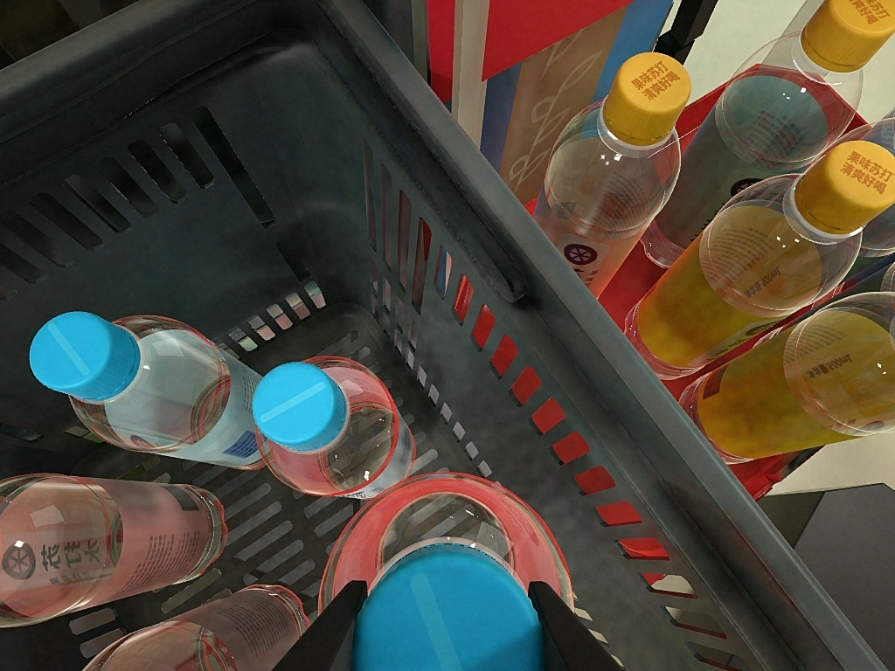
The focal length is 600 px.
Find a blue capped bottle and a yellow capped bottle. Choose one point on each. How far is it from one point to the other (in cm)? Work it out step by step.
Blue capped bottle: at (196, 376), depth ≈ 25.1 cm
Yellow capped bottle: at (671, 326), depth ≈ 33.7 cm
Offset in the image plane ≈ 23.2 cm
Depth offset = 33.7 - 25.1 = 8.6 cm
Distance = sqrt(offset in the image plane^2 + depth offset^2) = sqrt(23.2^2 + 8.6^2) = 24.7 cm
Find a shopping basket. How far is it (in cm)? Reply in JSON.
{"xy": [308, 74], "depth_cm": 24.6}
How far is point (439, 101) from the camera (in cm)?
20.1
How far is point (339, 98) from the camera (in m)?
0.239
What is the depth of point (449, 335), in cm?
28.0
